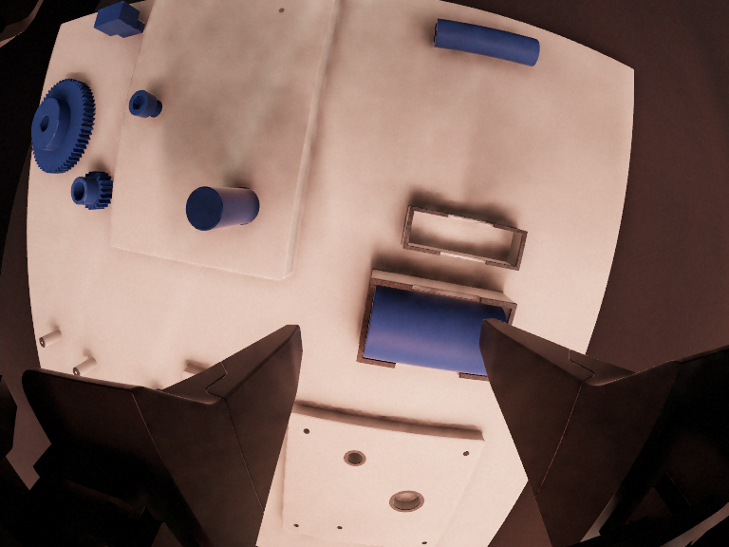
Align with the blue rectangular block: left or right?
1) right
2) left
2) left
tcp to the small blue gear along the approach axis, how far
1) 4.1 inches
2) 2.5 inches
2) 2.5 inches
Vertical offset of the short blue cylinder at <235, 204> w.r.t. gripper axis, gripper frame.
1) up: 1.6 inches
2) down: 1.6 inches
1) up: 1.6 inches
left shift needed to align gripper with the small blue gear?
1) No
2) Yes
2) Yes
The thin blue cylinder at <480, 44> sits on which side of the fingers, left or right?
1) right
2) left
1) right
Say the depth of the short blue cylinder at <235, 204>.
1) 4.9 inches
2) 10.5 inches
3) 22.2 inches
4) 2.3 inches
1) 4.9 inches
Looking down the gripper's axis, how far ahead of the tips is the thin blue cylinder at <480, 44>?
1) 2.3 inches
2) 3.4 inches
1) 2.3 inches
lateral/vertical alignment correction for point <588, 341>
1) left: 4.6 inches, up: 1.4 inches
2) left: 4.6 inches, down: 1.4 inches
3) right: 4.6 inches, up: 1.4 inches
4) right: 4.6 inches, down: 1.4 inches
4) right: 4.6 inches, down: 1.4 inches
